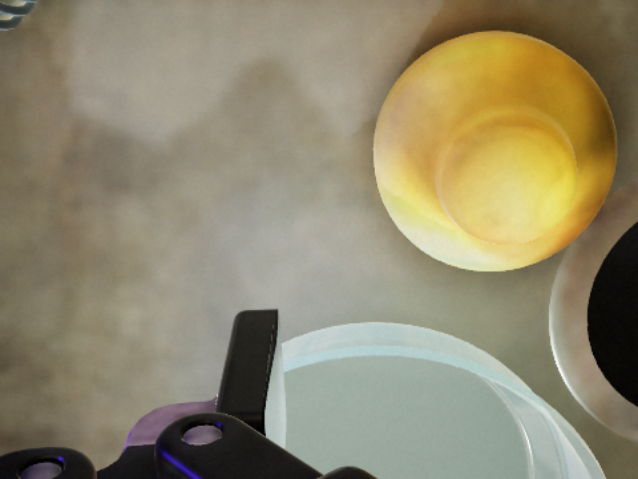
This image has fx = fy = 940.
[INFO] distance camera to the spot at pixel (491, 141): 24.0 centimetres.
[INFO] the spot at pixel (311, 13) depth from viewpoint: 27.3 centimetres.
[INFO] the spot at pixel (57, 438) depth value: 32.0 centimetres.
[INFO] est. distance the spot at pixel (56, 149) to the spot at pixel (311, 13): 8.8 centimetres.
[INFO] estimated 3D distance, the spot at pixel (129, 282) to the spot at pixel (491, 141): 12.7 centimetres.
